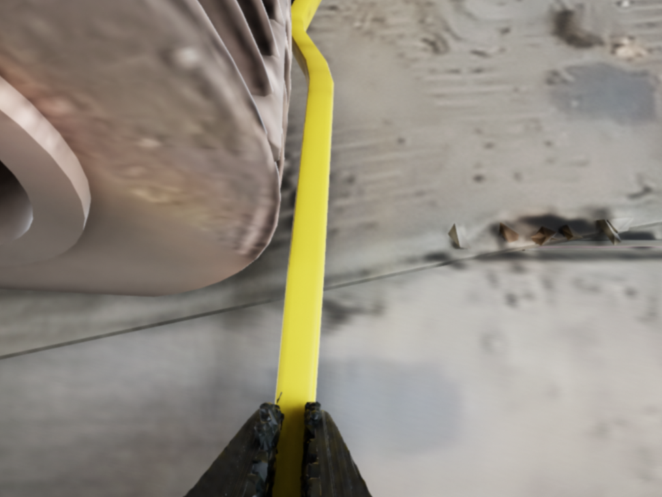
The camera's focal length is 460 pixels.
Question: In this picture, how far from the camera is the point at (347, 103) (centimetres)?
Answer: 16.0 cm

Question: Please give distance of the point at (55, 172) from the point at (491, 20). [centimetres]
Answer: 17.7 cm

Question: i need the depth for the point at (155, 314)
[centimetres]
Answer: 12.2 cm

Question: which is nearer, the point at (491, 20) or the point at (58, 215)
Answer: The point at (58, 215)

